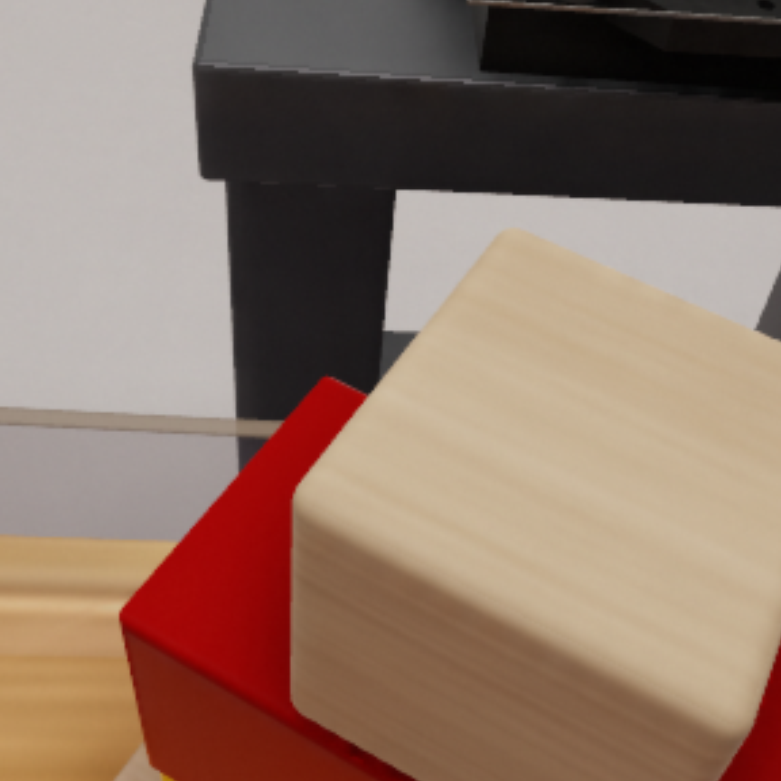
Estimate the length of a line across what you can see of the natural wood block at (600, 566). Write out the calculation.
Physical size ≈ 2.8 cm
Endpoints: (328, 448), (780, 645)
Apparent size = √((780 - 328)² + (645 - 448)²) = 493 px
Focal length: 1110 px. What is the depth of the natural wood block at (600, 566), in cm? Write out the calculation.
Depth = focal length × physical size / apparent size = 1110 × 2.8 / 493 = 6.3 cm
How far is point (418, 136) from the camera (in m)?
0.248
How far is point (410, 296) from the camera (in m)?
1.184
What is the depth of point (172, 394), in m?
1.045
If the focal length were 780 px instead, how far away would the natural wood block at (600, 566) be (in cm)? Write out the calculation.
Depth = focal length × physical size / apparent size = 780 × 2.8 / 493 = 4.4 cm
